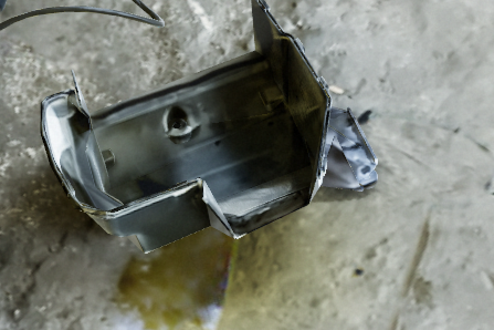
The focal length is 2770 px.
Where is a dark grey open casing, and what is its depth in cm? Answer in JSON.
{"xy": [279, 103], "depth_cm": 285.9}
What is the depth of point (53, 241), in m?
2.804
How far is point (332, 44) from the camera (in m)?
2.910
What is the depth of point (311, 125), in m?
2.786
